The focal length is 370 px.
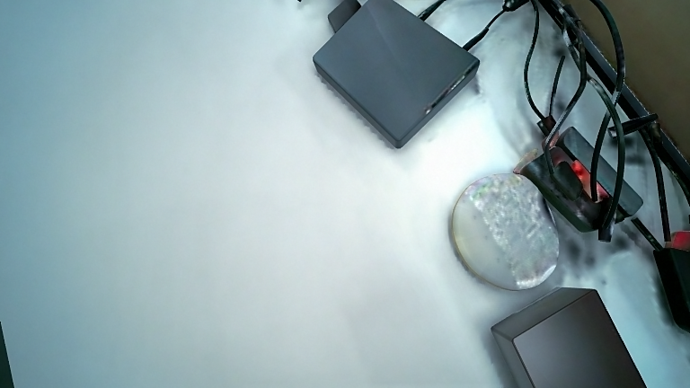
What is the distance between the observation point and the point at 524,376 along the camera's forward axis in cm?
30.4

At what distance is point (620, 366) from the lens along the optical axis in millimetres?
282

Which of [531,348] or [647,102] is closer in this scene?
[531,348]

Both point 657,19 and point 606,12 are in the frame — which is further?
point 657,19

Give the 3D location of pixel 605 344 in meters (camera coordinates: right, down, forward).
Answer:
(0.200, 0.115, 0.287)

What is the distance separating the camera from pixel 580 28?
1.314 feet

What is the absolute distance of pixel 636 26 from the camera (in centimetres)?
40.1

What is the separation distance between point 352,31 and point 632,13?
304 mm

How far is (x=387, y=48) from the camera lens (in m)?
0.417

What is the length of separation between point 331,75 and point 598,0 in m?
0.252

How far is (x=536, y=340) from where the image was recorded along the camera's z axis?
29.4 cm

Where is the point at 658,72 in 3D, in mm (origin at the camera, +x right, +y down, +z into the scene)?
(324, -126, 387)

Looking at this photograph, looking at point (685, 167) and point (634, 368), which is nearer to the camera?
point (634, 368)

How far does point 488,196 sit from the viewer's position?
14.58 inches

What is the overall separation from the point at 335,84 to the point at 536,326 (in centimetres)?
31.0

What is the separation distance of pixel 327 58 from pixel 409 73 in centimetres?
9.4

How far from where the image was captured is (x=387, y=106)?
0.402 m
